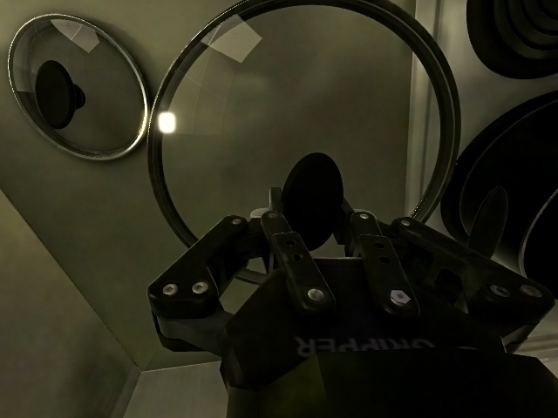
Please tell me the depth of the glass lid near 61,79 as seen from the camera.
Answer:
0.217 m
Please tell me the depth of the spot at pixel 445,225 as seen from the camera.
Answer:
0.401 m
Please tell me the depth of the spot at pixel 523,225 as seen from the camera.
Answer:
0.272 m
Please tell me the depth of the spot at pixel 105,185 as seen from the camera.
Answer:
0.323 m
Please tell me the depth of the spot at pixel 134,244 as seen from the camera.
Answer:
0.371 m
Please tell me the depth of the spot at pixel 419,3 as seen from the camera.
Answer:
0.265 m
